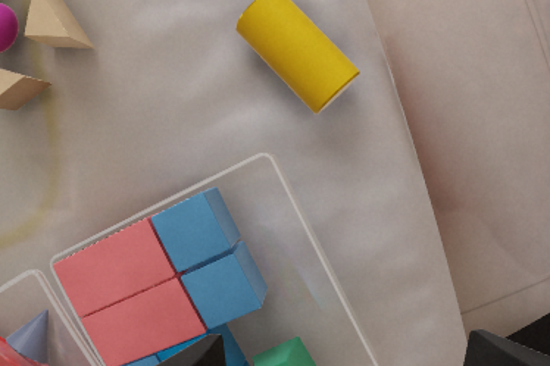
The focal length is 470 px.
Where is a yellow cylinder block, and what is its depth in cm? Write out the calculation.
Position in the image: (294, 50)
Endpoints: (250, 4), (339, 94)
Span in the image = sqrt((339 - 250)^2 + (94 - 4)^2) = 127 px
Physical span: about 3.9 cm
Distance = focal length * physical span / span in the image = 470 * 3.9 / 127 = 14.4 cm
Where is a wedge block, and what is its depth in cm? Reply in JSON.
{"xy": [44, 6], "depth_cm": 13.6}
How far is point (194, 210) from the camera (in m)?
0.134
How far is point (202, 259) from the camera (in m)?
0.134
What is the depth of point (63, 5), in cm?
15.2
